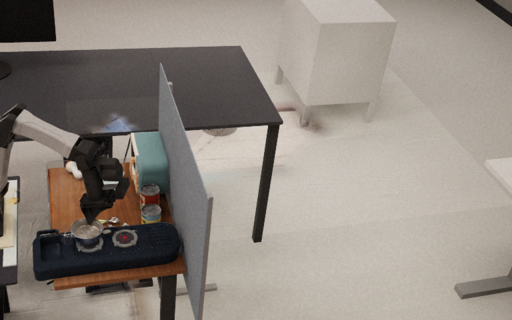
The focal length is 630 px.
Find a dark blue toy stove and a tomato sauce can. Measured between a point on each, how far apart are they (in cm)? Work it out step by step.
Dark blue toy stove: pixel (167, 247), depth ~ 203.7 cm
Tomato sauce can: pixel (150, 190), depth ~ 221.0 cm
Gap across the image ~ 19.4 cm
Depth gap = 221.0 - 203.7 = 17.3 cm
Total distance = sqrt(gap across the image**2 + depth gap**2) = sqrt(19.4**2 + 17.3**2) = 26.0 cm
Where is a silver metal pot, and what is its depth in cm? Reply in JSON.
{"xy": [79, 227], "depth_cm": 202.8}
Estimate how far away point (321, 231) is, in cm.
327.7
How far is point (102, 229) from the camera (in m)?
2.003
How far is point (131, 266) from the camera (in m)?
1.999
